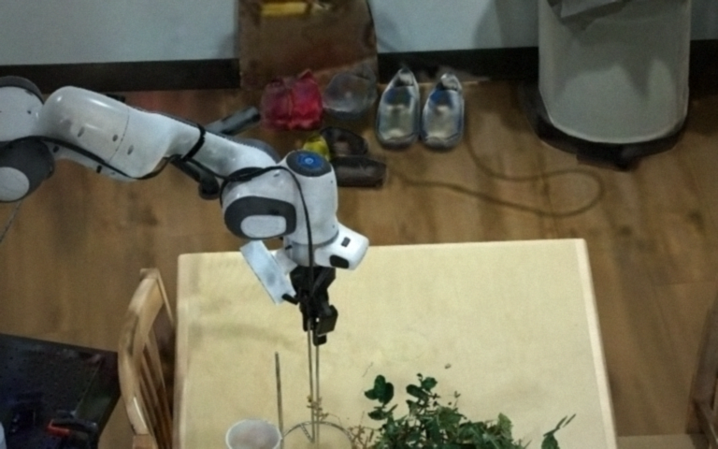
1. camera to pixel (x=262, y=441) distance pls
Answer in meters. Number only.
4.30
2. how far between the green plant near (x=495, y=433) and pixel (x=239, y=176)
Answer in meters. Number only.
0.60
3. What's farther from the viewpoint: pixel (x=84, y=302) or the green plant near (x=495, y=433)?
pixel (x=84, y=302)
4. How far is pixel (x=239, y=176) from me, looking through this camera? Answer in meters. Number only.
4.07
